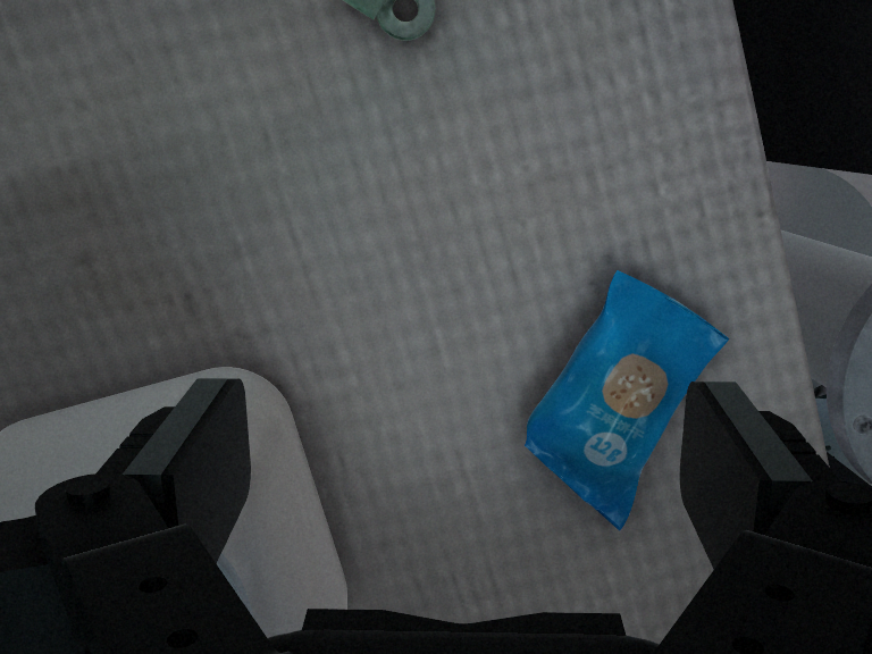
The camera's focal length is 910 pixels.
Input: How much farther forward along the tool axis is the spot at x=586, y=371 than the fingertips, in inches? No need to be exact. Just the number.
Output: 8
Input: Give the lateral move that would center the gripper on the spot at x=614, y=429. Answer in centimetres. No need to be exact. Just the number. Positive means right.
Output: 6
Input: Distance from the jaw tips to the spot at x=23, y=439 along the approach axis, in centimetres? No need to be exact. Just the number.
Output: 15
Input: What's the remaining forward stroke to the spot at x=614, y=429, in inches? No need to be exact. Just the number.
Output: 7
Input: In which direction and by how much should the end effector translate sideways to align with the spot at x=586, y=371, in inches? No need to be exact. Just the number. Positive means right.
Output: 2
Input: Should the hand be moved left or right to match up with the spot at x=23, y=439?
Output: left
